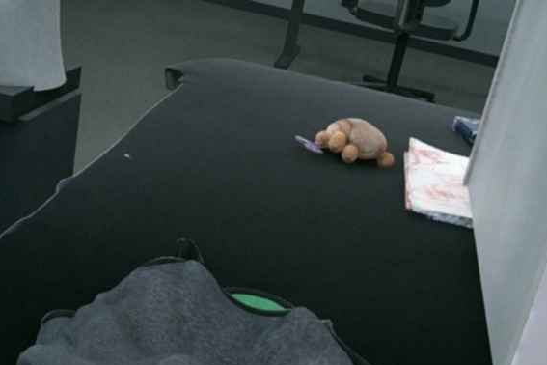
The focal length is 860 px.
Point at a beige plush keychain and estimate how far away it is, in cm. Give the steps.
Location: (344, 136)
Opposite edges: (343, 160), (348, 118)
Apparent size = √((348 − 343)² + (160 − 118)²) = 42 px
Actual size ≈ 4.8 cm
Depth = focal length × actual size / apparent size = 860 × 4.8 / 42 = 98.3 cm
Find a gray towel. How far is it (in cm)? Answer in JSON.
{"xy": [152, 323], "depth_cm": 49.6}
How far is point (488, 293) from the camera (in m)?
0.54
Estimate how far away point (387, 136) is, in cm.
107.1
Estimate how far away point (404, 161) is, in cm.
97.5
